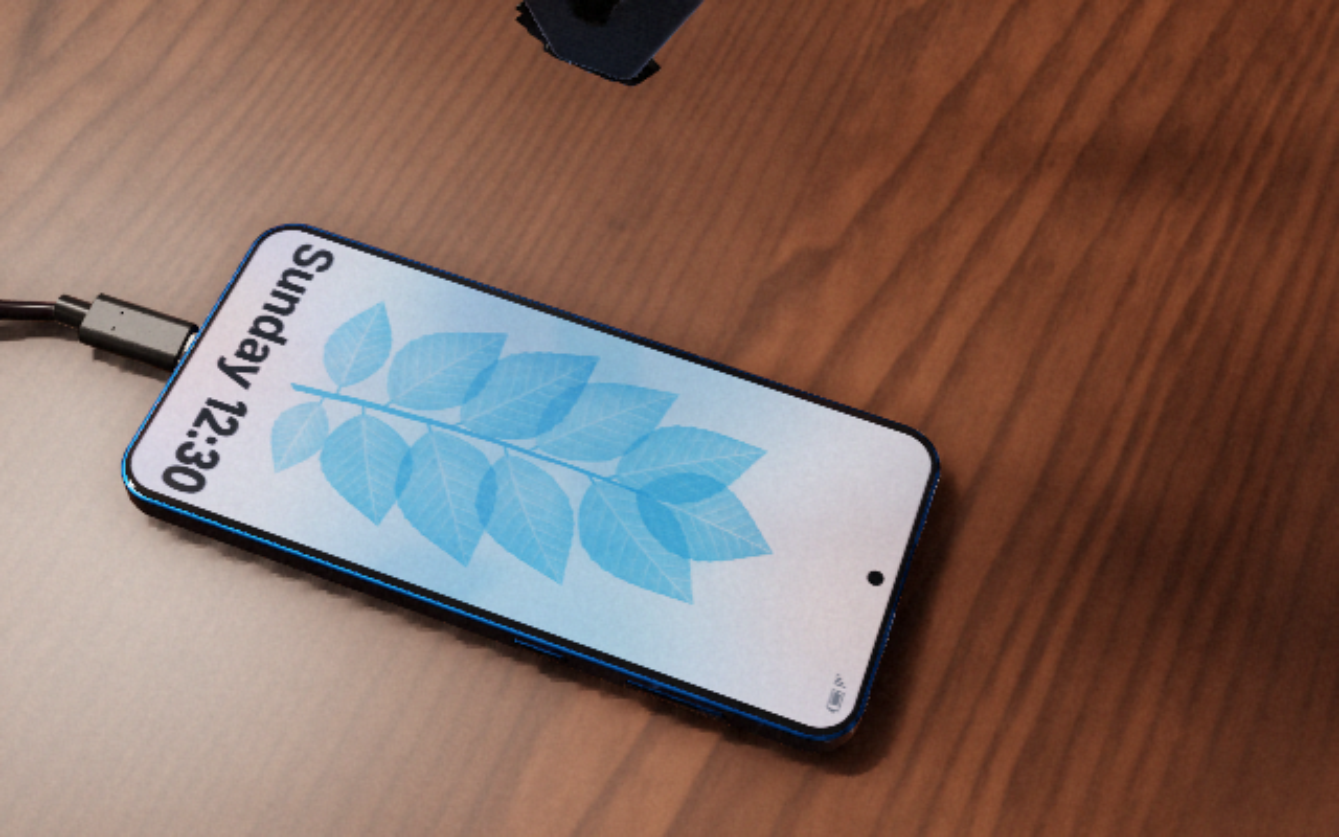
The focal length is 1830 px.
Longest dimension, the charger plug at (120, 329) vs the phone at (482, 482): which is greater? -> the phone
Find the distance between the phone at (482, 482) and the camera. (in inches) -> 14.8in or so.
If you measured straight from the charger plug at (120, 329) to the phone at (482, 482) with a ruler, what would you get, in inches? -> My estimate is 3.4in.
